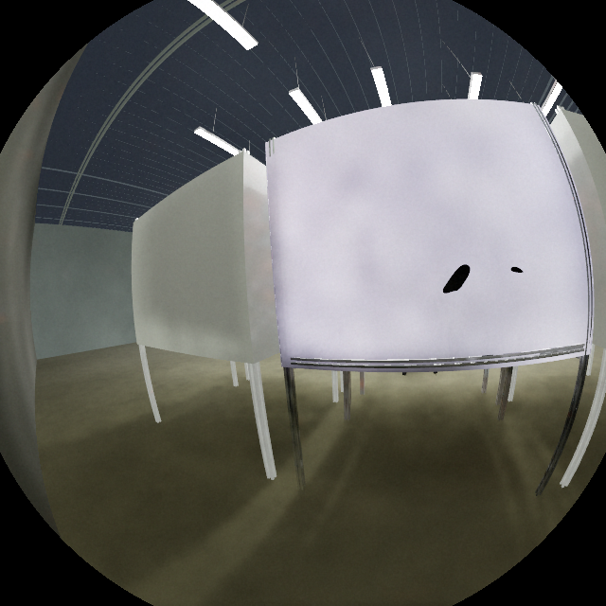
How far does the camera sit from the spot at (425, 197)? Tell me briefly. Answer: Roughly 0.624 m from the viewpoint.
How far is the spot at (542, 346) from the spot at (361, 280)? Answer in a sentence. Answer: My estimate is 0.689 m.
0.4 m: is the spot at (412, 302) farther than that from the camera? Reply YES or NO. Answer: YES
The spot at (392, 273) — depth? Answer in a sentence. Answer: The camera is 0.694 m from the spot at (392, 273).
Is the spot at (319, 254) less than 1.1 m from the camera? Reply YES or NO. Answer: YES
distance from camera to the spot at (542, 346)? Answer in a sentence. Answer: Its depth is about 0.463 m.
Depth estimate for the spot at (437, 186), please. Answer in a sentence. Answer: The camera is 0.601 m from the spot at (437, 186).
